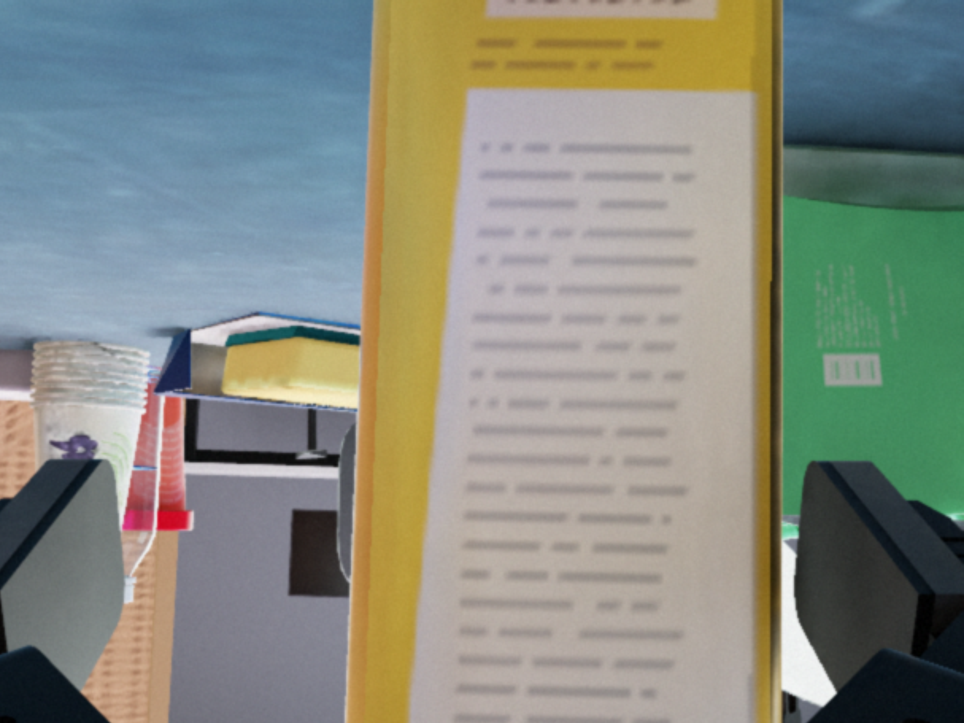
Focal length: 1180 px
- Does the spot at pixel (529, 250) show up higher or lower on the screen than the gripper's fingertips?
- The spot at pixel (529, 250) is higher in the image.
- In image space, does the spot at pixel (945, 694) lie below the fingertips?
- Yes.
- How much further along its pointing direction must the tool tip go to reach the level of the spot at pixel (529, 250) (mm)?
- About 6 millimetres, forward only.
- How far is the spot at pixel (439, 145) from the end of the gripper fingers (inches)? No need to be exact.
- roughly 2 inches
